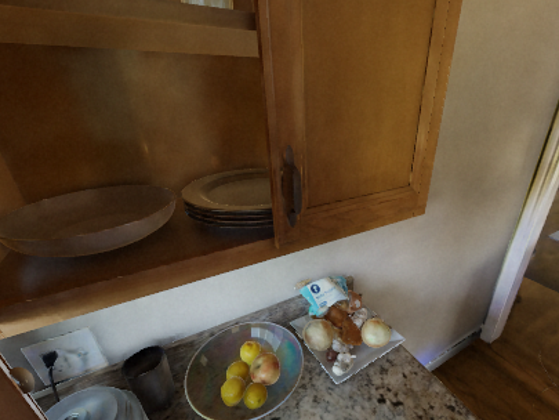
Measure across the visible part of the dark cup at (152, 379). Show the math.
Actual size ≈ 16.0 cm
Opposite edges: (138, 351), (165, 406)
Size in the image = √((165 − 138)² + (406 − 351)²) = 61 px
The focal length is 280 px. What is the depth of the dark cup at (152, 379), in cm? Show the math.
Depth = focal length × actual size / size in the image = 280 × 16.0 / 61 = 73.4 cm
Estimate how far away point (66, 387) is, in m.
0.663
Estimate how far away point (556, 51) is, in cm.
121.5
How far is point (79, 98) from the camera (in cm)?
49.9
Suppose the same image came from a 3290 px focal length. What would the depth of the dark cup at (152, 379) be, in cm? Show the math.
Depth = focal length × actual size / size in the image = 3290 × 16.0 / 61 = 863.0 cm
